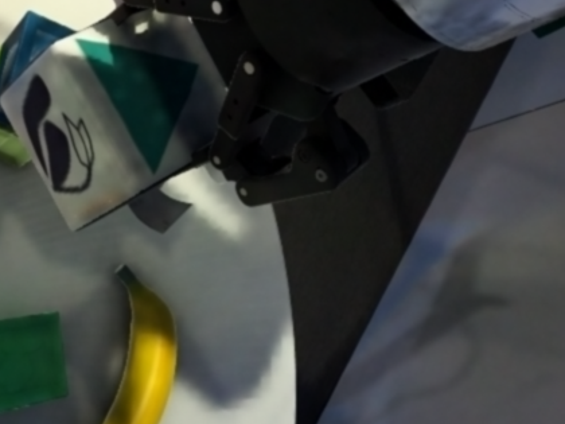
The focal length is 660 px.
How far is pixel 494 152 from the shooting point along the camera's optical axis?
191.7 cm

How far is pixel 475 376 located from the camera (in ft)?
4.345

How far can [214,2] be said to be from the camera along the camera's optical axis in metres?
0.246

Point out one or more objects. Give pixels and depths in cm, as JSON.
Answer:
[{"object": "lime cube", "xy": [10, 147], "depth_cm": 44.4}, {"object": "yellow banana", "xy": [148, 400], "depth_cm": 46.2}, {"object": "green cube", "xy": [0, 376], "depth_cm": 38.9}]

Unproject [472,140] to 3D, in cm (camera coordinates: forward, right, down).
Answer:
(205.5, 57.9, -21.9)

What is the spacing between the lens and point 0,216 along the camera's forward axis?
0.455 m

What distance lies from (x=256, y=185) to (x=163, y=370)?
0.237 meters

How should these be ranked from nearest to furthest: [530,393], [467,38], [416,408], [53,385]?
[467,38] < [53,385] < [530,393] < [416,408]

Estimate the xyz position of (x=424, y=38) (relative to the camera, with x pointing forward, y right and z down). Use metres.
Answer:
(0.201, 0.043, -0.052)

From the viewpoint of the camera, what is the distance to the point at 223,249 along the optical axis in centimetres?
57.0

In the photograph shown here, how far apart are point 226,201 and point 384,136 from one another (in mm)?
1360

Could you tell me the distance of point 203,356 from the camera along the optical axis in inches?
21.21

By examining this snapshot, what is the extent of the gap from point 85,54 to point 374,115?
5.388ft

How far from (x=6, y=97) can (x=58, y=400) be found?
0.770 ft

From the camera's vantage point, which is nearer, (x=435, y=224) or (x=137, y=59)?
(x=137, y=59)

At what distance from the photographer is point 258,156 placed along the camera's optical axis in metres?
0.300

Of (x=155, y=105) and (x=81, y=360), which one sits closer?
(x=155, y=105)

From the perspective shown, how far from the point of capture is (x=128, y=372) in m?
0.472
